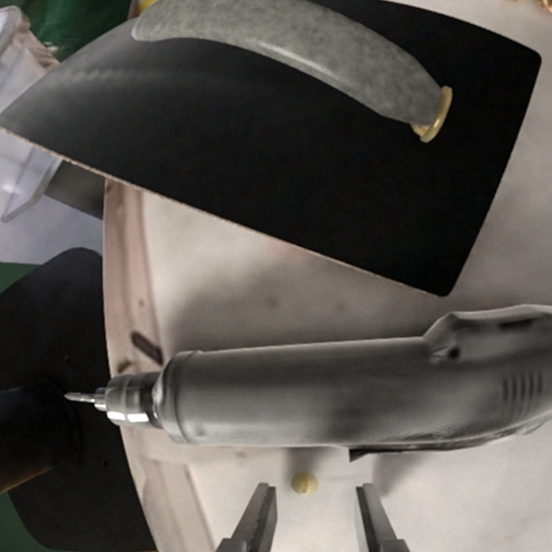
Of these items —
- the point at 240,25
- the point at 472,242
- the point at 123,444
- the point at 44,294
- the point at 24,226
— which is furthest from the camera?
the point at 24,226

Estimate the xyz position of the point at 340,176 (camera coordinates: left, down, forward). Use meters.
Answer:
(-0.022, -0.035, 0.120)

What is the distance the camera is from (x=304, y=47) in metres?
0.083

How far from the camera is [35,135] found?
0.426 feet

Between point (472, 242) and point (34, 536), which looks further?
point (34, 536)

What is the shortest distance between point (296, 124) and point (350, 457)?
0.399 feet

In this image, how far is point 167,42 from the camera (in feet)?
0.456

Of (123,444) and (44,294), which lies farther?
(44,294)

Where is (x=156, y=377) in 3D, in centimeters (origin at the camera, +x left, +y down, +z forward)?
(4.6, 3.8, 12.6)

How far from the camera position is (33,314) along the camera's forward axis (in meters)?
0.578

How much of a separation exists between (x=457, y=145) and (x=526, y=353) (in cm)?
7.8

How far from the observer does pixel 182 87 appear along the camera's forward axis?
128 mm

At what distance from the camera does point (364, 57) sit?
0.083 meters

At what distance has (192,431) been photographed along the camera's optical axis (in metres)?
0.108

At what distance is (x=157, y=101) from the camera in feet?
0.422

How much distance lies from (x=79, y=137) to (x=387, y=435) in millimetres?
165

